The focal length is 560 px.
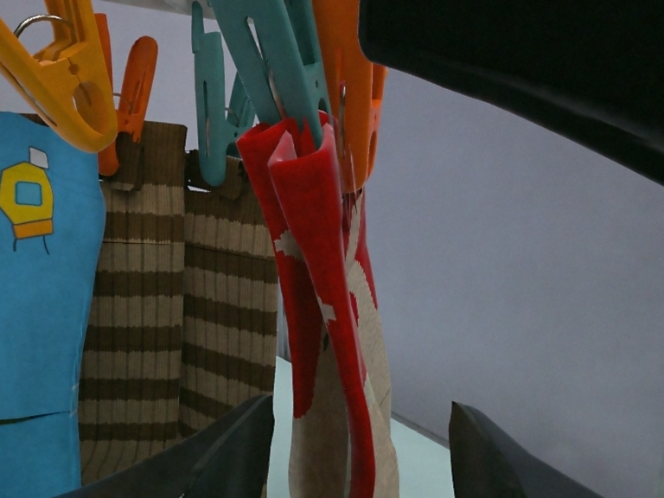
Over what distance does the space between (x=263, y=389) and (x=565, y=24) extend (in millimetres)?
220

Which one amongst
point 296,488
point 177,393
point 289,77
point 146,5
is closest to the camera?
point 289,77

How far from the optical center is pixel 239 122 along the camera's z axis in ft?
0.83

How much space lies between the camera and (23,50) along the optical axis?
0.406 feet

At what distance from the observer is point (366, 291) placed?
199mm

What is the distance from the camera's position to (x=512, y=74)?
0.07 metres

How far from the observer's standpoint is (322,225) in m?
0.10

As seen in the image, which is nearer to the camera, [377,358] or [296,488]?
[296,488]

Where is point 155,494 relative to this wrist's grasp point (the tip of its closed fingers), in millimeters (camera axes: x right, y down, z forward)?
(-32, -2, -61)

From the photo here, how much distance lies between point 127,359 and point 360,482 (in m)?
0.17

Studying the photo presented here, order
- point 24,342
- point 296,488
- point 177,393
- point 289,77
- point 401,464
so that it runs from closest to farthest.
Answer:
point 289,77, point 296,488, point 24,342, point 177,393, point 401,464

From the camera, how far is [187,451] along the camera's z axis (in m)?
0.10

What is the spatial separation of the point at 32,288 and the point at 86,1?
105mm

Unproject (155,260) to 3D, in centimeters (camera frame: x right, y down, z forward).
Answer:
(-7.8, 0.5, 24.9)

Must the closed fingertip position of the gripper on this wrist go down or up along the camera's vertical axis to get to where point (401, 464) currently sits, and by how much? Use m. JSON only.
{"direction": "down", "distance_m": 0.166}

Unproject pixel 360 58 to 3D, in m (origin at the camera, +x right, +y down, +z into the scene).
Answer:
(0.008, -0.050, 0.147)

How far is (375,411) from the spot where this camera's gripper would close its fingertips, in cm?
4.9

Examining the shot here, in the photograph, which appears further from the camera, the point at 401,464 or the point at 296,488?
the point at 401,464

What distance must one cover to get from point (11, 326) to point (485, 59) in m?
0.18

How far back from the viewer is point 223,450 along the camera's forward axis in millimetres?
102

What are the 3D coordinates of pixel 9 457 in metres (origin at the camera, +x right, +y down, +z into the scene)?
(-0.110, 0.071, 0.192)

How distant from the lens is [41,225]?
19.8cm

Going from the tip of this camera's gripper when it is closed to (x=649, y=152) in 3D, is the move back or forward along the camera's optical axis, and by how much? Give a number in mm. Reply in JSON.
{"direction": "back", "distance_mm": 90}

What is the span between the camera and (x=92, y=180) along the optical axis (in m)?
0.21

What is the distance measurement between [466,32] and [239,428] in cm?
8.3

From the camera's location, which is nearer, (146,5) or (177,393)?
(146,5)

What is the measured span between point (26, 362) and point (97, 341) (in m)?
0.06
